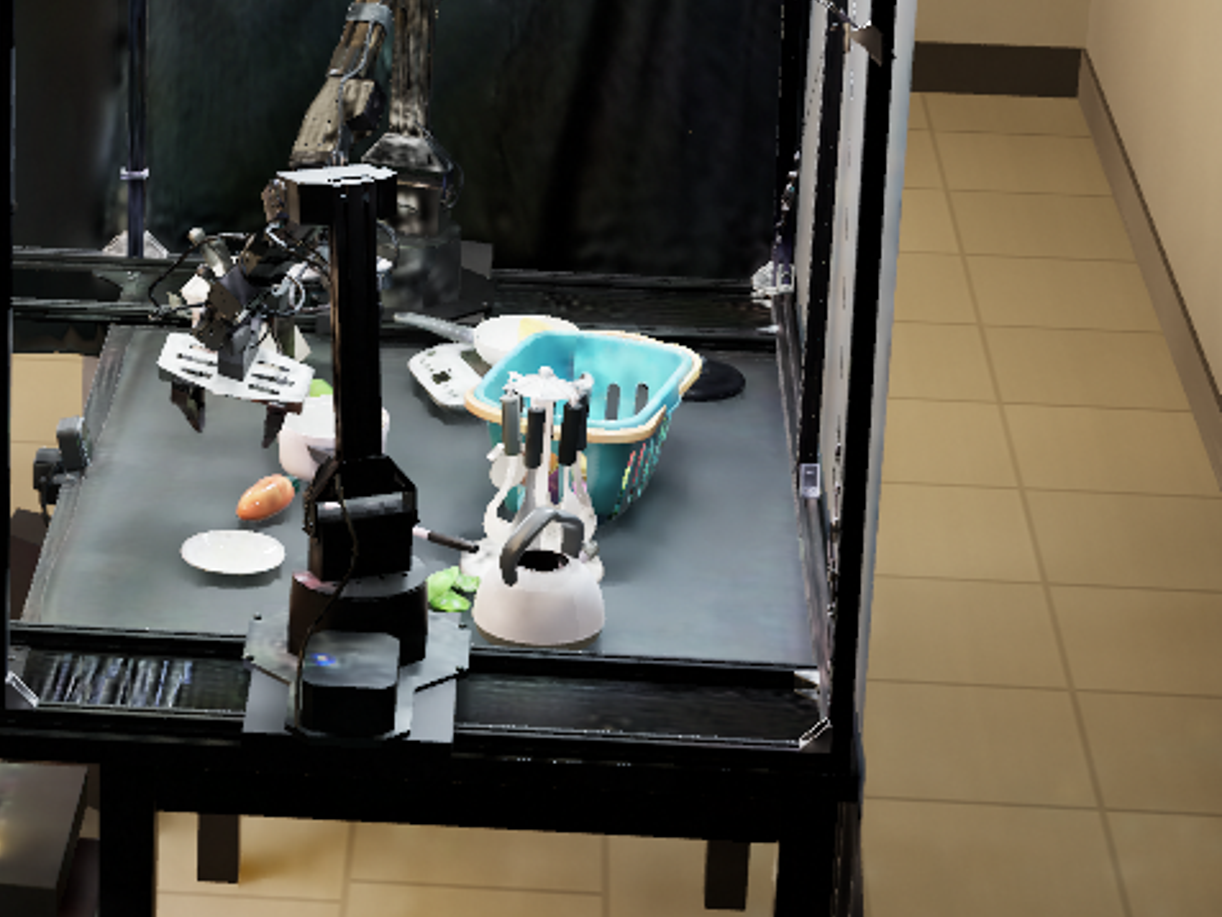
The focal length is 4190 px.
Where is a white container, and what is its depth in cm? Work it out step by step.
Location: (523, 613)
Endpoints: (484, 577), (594, 577)
Apparent span = 594 - 484 = 110 px
Physical span: about 10.3 cm
Distance from the camera = focal length * physical span / apparent span = 4190 * 10.3 / 110 = 392.3 cm
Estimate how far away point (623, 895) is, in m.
5.04
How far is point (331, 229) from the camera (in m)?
3.74
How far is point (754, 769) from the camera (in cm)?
369.2
